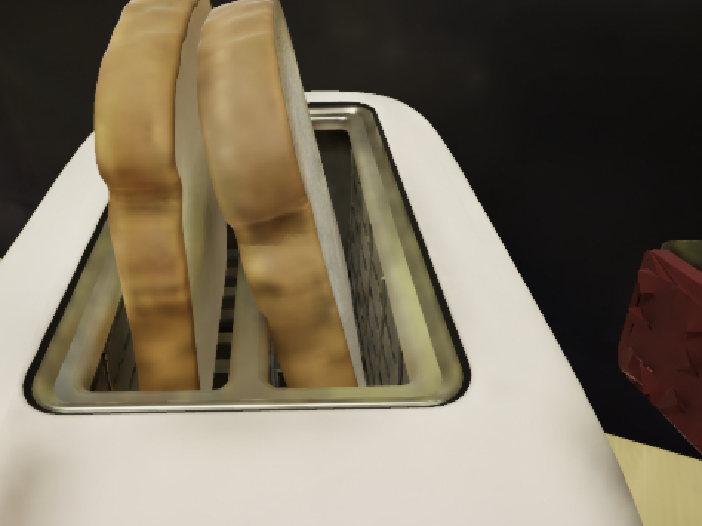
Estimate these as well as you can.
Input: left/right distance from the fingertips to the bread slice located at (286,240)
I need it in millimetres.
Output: right 2
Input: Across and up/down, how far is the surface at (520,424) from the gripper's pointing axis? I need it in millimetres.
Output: right 42, down 30
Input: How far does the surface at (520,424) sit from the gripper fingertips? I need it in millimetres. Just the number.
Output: 54
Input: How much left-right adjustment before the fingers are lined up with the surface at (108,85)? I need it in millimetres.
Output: left 34
